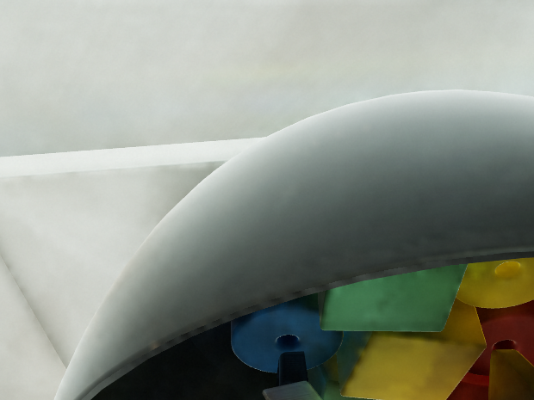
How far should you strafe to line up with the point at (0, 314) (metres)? left: 0.111 m
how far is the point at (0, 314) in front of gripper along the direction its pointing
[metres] 0.021 m
